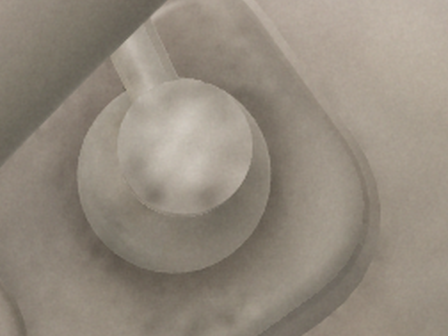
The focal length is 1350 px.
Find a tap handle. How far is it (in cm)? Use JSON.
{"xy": [207, 152], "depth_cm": 17.0}
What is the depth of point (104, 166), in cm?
18.7
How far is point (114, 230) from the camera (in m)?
0.192
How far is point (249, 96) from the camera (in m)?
0.216
